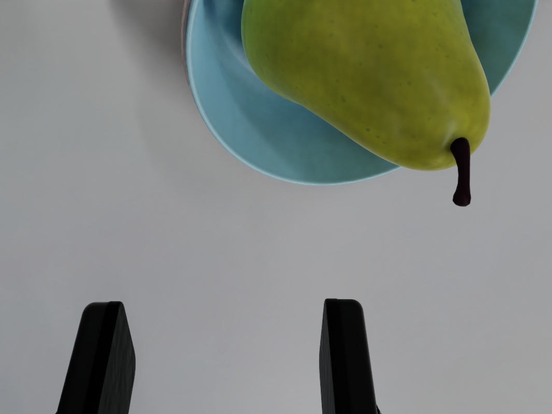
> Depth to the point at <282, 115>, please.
~25.6 centimeters
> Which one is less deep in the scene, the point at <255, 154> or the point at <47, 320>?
the point at <255, 154>
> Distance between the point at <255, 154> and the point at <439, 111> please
~7.5 centimeters
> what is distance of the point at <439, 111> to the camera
~18.0 centimeters
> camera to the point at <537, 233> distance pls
~40.0 centimeters
